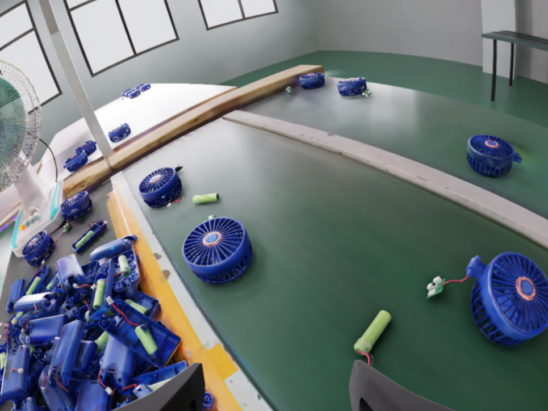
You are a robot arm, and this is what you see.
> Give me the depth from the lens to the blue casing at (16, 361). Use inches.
about 9.5 inches
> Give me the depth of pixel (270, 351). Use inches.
about 10.6 inches
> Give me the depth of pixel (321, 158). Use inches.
about 21.6 inches
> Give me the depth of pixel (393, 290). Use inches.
about 11.5 inches
